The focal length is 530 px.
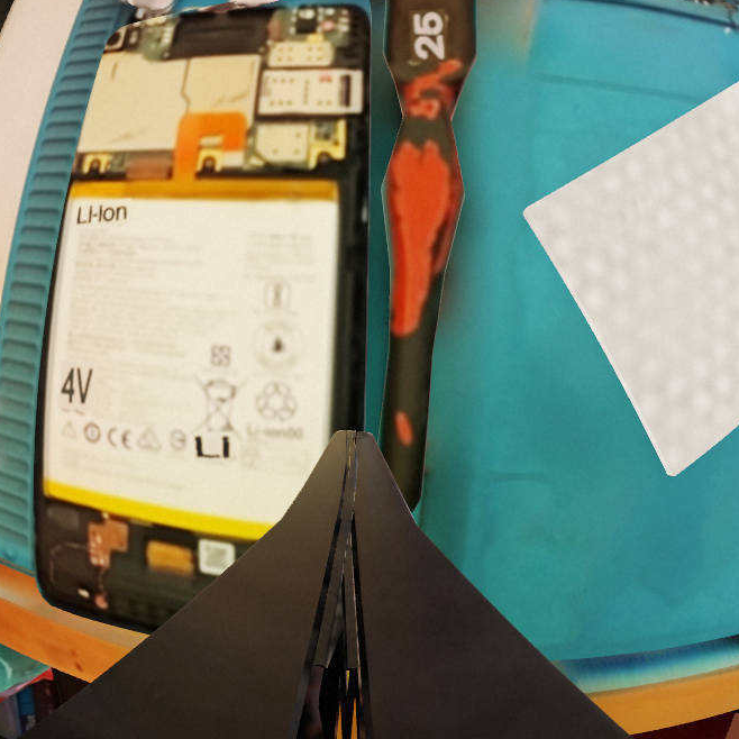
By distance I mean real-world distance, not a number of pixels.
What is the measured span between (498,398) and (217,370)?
0.08 meters

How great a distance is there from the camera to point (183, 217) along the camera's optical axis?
5.51 inches

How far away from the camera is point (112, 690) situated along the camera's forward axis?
3.5 cm

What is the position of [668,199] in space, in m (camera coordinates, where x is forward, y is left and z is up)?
(0.138, -0.092, 0.047)

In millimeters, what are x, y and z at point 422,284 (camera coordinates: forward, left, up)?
(132, -13, 21)

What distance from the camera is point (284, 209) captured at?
5.45 inches

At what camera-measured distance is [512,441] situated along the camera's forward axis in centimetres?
14.3

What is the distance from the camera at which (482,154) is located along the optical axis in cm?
14.5

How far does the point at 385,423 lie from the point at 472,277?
4.7cm

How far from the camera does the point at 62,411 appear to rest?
0.462ft

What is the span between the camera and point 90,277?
0.14 meters

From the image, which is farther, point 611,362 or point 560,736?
point 611,362

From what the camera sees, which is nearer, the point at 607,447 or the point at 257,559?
the point at 257,559

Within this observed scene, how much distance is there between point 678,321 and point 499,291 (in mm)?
56

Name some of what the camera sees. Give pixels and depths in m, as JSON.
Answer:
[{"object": "white bubble wrap sheet", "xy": [700, 290], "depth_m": 0.137}, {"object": "opened phone", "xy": [207, 349], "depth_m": 0.139}]

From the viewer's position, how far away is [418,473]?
13.6 centimetres

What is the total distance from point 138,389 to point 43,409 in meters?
0.04

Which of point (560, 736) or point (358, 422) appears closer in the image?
point (560, 736)
